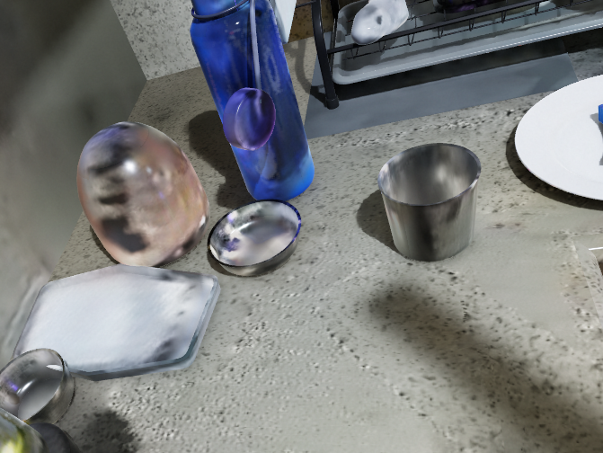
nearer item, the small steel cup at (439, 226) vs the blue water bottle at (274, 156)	The small steel cup.
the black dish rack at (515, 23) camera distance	82.8 centimetres.
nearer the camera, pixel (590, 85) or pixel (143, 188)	Pixel (143, 188).
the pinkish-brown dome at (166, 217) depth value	63.8 centimetres.
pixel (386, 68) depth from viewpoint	80.7 centimetres.
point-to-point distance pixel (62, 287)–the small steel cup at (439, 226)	47.4 centimetres.
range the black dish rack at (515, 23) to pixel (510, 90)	11.1 centimetres.
